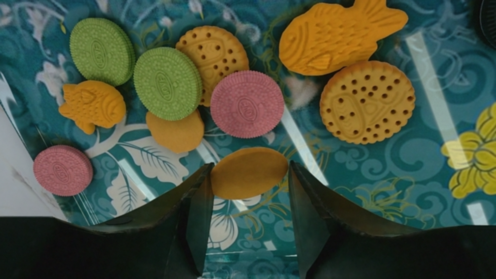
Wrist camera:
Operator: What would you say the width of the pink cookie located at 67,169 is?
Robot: Close to 0.044 metres.
